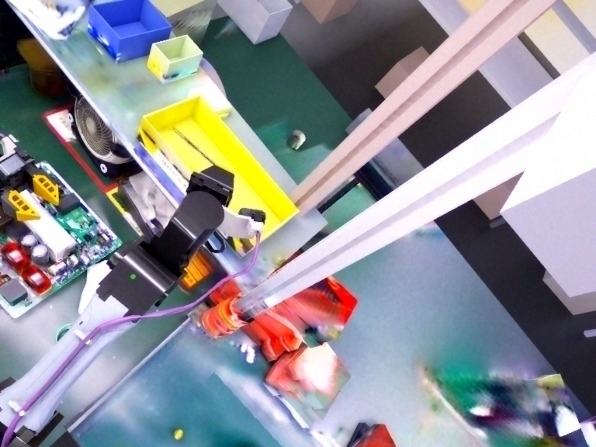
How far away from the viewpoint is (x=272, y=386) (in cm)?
104.6

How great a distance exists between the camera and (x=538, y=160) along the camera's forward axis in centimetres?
16.2

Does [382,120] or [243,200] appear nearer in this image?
[382,120]

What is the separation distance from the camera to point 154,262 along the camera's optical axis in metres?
0.518

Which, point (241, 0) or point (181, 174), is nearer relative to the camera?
point (181, 174)

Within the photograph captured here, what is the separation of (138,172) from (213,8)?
604 millimetres

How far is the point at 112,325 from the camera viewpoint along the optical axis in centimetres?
47.9

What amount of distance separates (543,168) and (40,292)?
983 mm

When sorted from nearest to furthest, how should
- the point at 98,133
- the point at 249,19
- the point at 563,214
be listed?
the point at 563,214, the point at 98,133, the point at 249,19

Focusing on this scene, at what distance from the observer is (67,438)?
1419mm

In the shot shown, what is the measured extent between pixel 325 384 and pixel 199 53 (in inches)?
33.40

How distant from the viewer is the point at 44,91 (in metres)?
1.094

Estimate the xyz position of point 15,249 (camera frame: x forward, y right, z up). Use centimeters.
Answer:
(85.2, -60.1, -5.5)

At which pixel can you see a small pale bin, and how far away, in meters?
(166, 68), 0.846 meters

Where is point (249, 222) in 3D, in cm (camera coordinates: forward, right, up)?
(62.1, -7.5, 0.2)

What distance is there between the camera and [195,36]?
1317mm

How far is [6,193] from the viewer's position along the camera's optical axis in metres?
0.723

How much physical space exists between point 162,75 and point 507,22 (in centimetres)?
67.3
